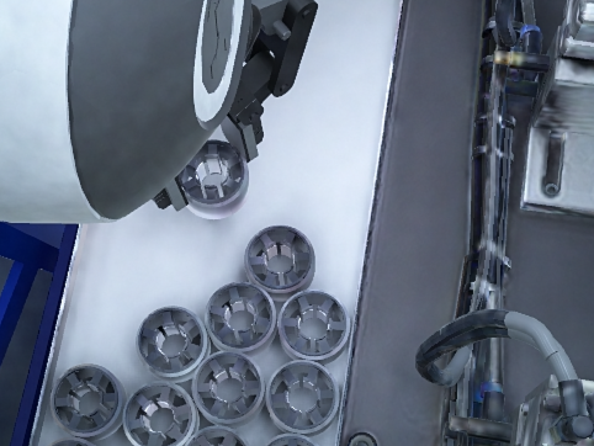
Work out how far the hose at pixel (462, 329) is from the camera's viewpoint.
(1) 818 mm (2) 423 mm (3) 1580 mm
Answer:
(2) 423 mm
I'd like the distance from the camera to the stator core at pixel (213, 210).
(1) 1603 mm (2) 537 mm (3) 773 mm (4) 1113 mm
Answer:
(2) 537 mm
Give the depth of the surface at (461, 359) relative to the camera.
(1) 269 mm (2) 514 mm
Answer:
(2) 514 mm
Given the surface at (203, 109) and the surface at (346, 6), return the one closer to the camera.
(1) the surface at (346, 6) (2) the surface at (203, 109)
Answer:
(2) the surface at (203, 109)
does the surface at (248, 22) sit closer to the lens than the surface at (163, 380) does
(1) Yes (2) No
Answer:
(1) Yes
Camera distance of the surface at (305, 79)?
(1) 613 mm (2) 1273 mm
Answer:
(1) 613 mm
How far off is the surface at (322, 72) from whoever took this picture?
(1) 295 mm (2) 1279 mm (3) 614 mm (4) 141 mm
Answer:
(3) 614 mm
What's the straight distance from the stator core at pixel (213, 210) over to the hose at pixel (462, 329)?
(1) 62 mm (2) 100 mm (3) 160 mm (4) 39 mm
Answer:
(3) 160 mm
